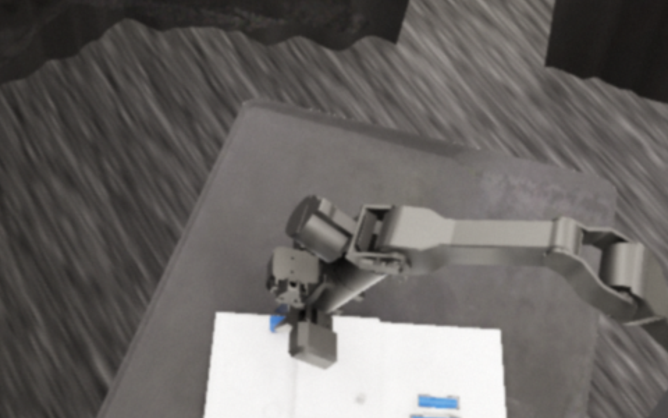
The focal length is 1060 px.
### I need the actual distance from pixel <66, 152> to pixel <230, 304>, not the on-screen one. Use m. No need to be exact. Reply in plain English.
Roughly 1.2 meters in a straight line.

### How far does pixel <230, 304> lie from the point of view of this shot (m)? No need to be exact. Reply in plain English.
About 1.4 meters from the camera.

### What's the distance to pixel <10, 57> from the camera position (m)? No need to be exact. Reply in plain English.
About 2.6 meters.

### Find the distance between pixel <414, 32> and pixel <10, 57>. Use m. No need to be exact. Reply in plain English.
1.0 meters or so.

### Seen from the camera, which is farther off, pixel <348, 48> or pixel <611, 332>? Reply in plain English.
Pixel <348, 48> is deeper.

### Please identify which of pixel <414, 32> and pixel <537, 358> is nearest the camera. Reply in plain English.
That would be pixel <537, 358>.

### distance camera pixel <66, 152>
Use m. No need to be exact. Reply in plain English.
That's 2.5 meters.

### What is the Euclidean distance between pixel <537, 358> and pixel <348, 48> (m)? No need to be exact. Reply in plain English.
Around 1.5 meters, point to point.

